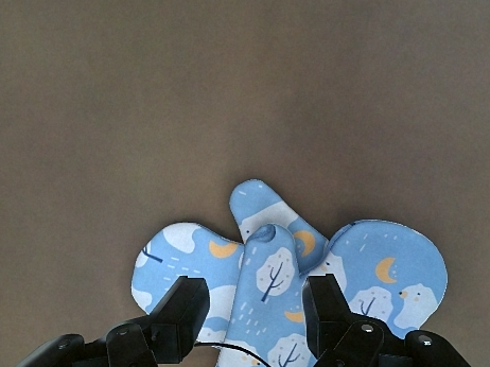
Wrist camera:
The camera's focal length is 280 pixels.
lateral correction for point (x=364, y=211): right
tool-frame up/down offset to point (x=226, y=230) (cm; use signs: + is up): +0.6
TCP to point (x=226, y=230) along tool axis (cm): 10.7
